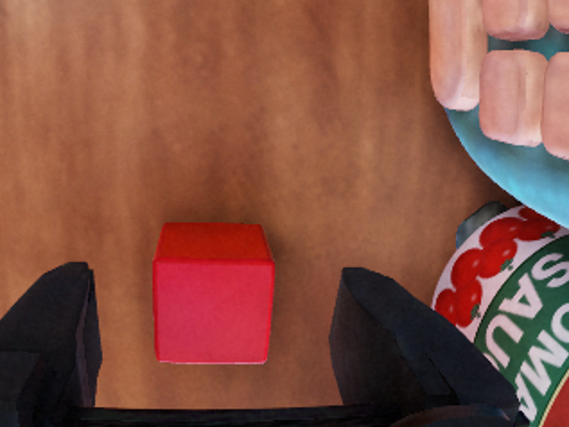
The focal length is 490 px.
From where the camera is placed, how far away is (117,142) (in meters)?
0.130

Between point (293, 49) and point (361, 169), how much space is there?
0.039 m

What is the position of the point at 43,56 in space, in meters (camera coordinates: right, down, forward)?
(-0.064, -0.045, 0.119)

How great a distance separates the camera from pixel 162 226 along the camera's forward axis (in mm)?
135

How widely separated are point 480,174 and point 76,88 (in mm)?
124

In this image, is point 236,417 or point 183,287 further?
point 183,287

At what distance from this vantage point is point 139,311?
145 millimetres

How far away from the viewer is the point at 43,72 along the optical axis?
121mm

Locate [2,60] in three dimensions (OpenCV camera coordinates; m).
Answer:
(-0.077, -0.045, 0.117)

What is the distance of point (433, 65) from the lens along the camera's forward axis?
0.118 m

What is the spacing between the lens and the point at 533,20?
7.8 centimetres

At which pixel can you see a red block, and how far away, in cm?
(201, 307), 11.6 cm

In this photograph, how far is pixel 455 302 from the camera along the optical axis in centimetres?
14.5

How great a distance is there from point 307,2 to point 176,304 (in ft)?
0.286

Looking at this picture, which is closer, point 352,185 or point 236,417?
point 236,417

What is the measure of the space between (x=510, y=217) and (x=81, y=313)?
129 mm

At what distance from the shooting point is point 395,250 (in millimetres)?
152
